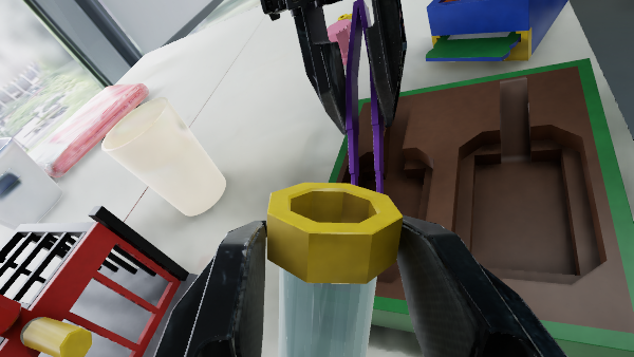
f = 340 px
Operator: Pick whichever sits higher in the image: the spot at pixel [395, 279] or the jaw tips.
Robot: In the image, the jaw tips appear higher than the spot at pixel [395, 279].
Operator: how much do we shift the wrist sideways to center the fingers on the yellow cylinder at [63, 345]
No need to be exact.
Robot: Around 11 cm left.
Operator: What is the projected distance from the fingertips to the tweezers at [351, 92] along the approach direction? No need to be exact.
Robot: I'd say 11 cm.
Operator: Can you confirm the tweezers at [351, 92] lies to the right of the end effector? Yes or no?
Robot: Yes
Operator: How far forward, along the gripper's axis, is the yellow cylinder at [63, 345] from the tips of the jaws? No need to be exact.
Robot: 1 cm in the pointing direction.
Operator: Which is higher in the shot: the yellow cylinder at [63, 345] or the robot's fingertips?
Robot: In the shot, the robot's fingertips appear higher than the yellow cylinder at [63, 345].
